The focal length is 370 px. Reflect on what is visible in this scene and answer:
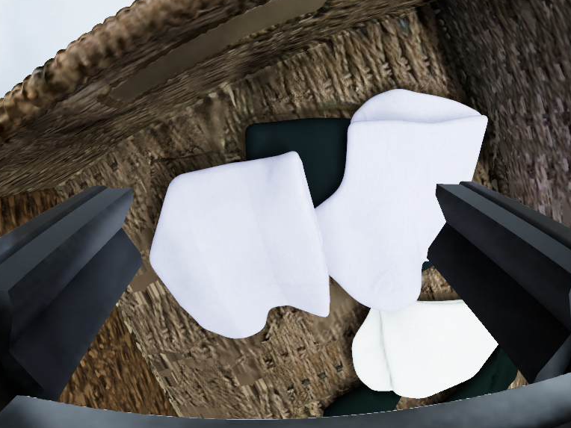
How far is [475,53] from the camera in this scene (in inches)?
6.77

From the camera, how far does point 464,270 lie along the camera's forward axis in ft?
0.26

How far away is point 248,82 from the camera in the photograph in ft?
0.62

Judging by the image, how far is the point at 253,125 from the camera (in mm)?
177

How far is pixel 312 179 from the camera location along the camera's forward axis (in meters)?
0.18

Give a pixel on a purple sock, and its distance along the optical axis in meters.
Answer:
[225, 252], 0.175 meters

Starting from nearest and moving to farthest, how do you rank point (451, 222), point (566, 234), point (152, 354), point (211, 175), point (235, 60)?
1. point (566, 234)
2. point (451, 222)
3. point (235, 60)
4. point (211, 175)
5. point (152, 354)

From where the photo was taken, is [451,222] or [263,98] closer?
[451,222]

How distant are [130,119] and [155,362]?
15.1cm

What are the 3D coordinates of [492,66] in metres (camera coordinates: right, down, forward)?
(0.108, -0.077, 0.165)

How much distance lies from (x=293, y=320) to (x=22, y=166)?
164 millimetres

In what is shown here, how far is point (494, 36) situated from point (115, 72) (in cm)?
16.7

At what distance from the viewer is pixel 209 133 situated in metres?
0.19

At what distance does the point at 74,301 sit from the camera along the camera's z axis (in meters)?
0.06

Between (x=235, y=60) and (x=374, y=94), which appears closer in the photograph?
(x=235, y=60)

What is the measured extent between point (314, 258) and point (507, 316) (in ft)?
0.35

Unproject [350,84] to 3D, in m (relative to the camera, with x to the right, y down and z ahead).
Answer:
(0.035, -0.069, 0.189)

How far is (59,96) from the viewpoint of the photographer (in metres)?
0.08
